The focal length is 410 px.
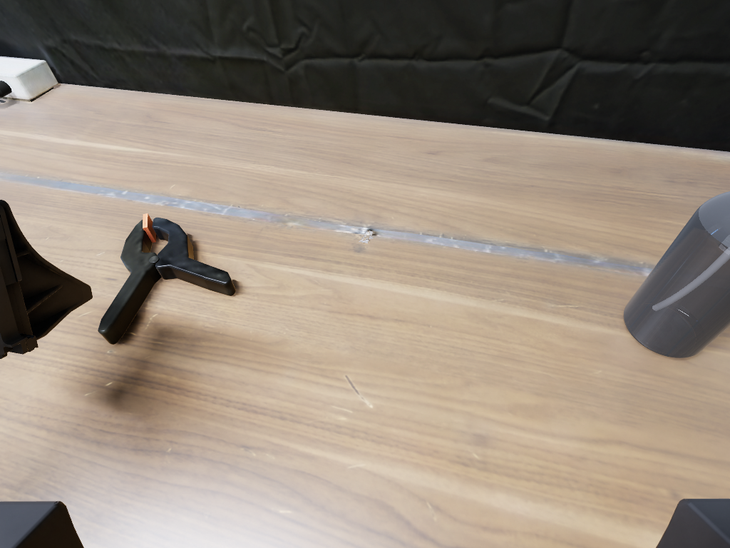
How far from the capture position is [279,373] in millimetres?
373

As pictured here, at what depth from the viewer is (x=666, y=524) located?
0.287 m

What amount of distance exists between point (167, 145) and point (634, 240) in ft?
2.121

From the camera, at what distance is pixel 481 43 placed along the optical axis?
0.567 metres

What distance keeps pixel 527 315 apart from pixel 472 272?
72 millimetres

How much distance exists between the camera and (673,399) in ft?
1.128

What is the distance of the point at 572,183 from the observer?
53.4cm

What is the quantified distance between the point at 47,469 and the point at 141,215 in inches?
11.98

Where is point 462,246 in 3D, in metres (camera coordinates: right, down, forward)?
(0.110, -0.031, 0.468)

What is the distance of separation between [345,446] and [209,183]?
40.4 centimetres

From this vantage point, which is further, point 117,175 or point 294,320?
point 117,175

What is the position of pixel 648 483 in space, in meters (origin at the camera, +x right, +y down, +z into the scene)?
(0.209, 0.154, 0.304)

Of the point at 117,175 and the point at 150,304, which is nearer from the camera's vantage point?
the point at 150,304

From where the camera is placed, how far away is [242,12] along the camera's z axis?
60.2cm

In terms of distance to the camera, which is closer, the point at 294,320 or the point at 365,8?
the point at 294,320

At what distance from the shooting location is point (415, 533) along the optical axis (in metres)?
0.289

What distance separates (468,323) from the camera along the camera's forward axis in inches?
15.77
